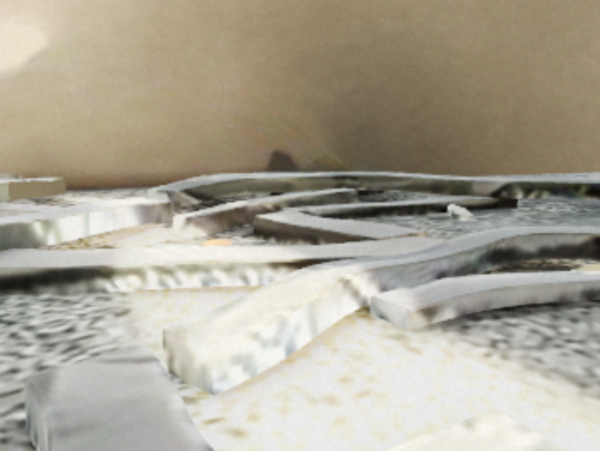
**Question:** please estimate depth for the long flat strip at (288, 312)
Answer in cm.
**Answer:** Roughly 30.2 centimetres

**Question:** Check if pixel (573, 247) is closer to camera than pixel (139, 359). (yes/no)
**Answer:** No

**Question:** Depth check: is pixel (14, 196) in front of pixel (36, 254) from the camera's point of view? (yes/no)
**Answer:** No

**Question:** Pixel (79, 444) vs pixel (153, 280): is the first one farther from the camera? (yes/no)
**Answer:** No

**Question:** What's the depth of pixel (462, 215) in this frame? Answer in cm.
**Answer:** Roughly 76.6 centimetres

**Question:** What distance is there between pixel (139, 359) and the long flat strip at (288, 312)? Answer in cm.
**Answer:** Roughly 8.4 centimetres

